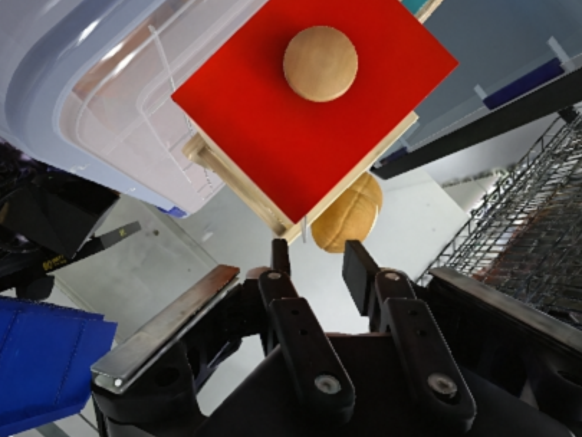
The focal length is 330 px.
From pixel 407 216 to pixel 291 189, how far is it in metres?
1.353

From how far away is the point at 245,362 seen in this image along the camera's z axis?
1.271 meters

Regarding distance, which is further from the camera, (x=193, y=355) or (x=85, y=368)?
(x=85, y=368)

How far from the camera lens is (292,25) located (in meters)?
0.163

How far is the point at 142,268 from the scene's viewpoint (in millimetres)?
1226

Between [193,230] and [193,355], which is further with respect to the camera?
[193,230]

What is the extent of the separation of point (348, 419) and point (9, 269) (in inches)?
18.79

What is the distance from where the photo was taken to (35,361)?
36.7cm

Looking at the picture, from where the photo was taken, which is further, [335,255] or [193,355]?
[335,255]

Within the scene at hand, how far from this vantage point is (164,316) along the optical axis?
90 millimetres

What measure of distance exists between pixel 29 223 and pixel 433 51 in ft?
1.304

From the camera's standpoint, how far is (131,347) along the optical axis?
0.078m

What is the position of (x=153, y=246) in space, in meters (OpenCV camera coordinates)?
(-0.536, 0.109, 1.237)

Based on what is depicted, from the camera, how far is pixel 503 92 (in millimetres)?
452

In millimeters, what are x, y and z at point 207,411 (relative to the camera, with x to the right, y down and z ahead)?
(-325, 748, 1235)

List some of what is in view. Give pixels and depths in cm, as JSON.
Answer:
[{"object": "wooden box", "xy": [260, 137], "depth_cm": 16.1}]

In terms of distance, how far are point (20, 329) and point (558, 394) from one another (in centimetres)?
45.2

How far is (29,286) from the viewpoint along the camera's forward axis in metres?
0.455
